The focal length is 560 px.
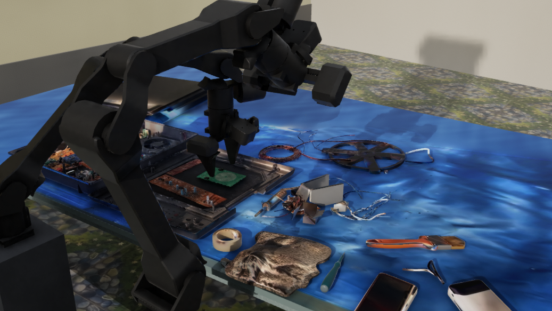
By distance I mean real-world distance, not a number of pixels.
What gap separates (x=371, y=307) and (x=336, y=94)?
33.8cm

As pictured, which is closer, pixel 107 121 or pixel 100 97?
pixel 107 121

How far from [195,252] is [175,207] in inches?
16.98

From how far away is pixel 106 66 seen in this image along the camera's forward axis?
643 mm

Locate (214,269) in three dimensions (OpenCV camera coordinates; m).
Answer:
(-0.108, 0.201, 0.999)

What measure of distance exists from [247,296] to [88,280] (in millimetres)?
595

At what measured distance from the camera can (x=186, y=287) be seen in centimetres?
76.2

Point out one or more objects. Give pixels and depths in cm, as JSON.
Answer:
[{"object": "green circuit board", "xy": [228, 178], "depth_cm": 130.5}, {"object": "dark spoked wheel", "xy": [372, 154], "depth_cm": 145.0}, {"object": "rough brown slab", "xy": [283, 253], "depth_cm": 100.8}, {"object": "orange handled brush", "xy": [432, 242], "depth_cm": 106.5}]

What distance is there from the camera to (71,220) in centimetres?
247.9

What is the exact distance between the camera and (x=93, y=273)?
6.971ft

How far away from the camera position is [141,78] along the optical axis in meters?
0.633

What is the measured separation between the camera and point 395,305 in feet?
2.925

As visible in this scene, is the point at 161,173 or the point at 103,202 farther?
the point at 161,173

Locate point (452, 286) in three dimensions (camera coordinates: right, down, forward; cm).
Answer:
(29.0, 21.5, 92.9)

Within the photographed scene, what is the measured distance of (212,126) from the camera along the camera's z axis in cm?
124.6

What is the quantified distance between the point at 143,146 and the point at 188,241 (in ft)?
2.371

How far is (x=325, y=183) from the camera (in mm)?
1266

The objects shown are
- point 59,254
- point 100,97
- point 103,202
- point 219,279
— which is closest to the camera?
point 100,97
